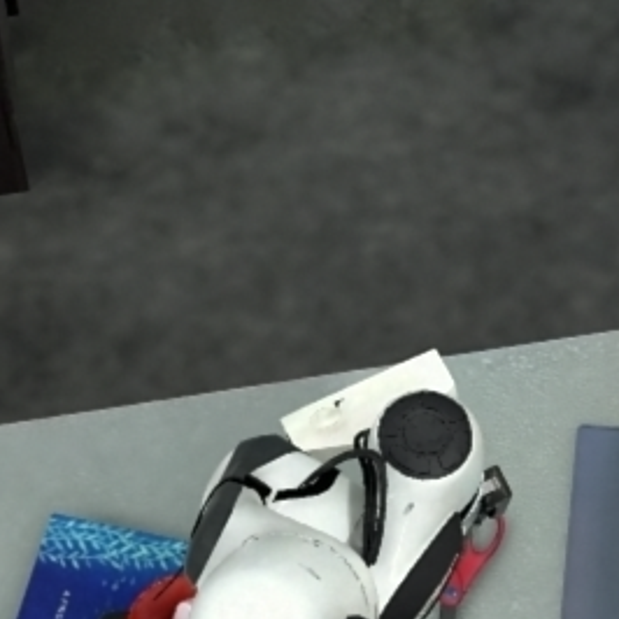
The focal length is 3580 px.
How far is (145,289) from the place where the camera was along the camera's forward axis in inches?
157.33

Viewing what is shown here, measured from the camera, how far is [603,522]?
9.710 ft

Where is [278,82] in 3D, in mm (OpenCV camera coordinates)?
(-36, -263, 4138)

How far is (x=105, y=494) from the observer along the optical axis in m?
3.00

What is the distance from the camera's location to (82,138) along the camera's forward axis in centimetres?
410.8

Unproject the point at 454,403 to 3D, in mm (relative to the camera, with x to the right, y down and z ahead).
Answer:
(104, 67, 2560)

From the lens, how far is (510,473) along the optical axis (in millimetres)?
2991

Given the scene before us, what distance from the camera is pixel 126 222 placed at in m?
4.04

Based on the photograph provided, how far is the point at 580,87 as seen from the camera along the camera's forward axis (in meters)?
4.12

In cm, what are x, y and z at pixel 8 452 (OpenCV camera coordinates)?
(-25.4, 12.1, 302.3)

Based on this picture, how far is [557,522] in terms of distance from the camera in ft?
9.73

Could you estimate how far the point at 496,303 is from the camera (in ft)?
13.01
